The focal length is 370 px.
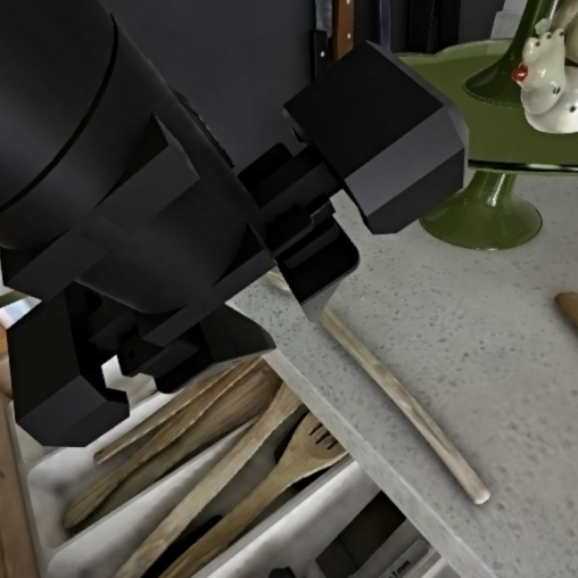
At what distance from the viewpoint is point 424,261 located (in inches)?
13.75

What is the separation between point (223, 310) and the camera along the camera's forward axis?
18.4 centimetres

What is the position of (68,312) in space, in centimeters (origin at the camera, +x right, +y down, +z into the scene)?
(-8.5, 1.1, 14.3)

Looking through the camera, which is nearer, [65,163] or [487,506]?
[65,163]

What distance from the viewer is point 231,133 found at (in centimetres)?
48.3

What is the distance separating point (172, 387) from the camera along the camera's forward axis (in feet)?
0.482

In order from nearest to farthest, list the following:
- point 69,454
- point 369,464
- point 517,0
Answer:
point 369,464 < point 69,454 < point 517,0

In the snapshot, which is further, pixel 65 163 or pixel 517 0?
pixel 517 0

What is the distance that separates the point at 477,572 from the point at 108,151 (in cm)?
23.7

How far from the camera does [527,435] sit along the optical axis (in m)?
0.213

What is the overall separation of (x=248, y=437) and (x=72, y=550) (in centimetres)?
17.2

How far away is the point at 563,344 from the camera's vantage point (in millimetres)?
263

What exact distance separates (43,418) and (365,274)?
27.1 centimetres

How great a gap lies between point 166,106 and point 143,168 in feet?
0.068

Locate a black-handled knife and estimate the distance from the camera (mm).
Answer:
(414, 39), 561 mm

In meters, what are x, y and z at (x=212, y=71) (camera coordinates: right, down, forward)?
(-0.084, -0.229, 0.437)

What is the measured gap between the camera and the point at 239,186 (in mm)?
120

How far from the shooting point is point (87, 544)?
29.1 centimetres
